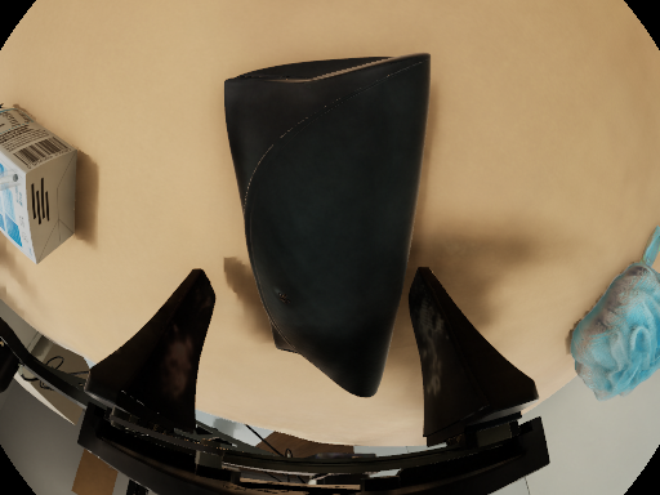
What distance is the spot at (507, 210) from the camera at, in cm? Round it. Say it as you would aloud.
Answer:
twelve centimetres
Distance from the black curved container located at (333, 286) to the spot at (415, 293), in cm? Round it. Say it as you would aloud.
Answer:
four centimetres
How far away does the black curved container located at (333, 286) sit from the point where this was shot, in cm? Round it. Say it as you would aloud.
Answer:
nine centimetres
